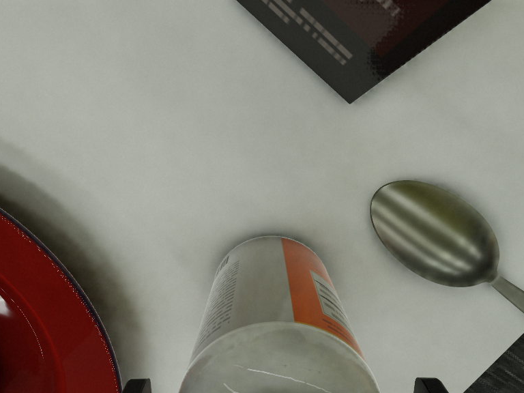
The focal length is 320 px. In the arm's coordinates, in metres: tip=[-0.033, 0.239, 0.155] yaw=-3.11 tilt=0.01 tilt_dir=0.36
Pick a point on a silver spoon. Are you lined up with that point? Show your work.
Silver spoon: at (446, 250)
Going straight down, the gripper lands at: (274, 289)
Gap right in the picture ≈ 0.080 m
Gap up in the picture ≈ 0.030 m
Picture right, in the arm's axes = (cos(yaw), sin(yaw)) = (cos(-3.11), sin(-3.11)) = (-1.000, -0.032)
Picture up, in the arm's axes = (-sin(yaw), cos(yaw)) = (0.032, -1.000)
Move = gap right * picture right + gap up * picture up = 0.080 * (-1.000, -0.032) + 0.030 * (0.032, -1.000) = (-0.079, -0.033) m
Goal = tip + move = (-0.033, 0.239) + (-0.079, -0.033) = (-0.112, 0.206) m
Length of the move = sqrt((-0.079)^2 + (-0.033)^2) = 0.086 m
Lined up (within 0.02 m)? 0.086 >= 0.02, so no
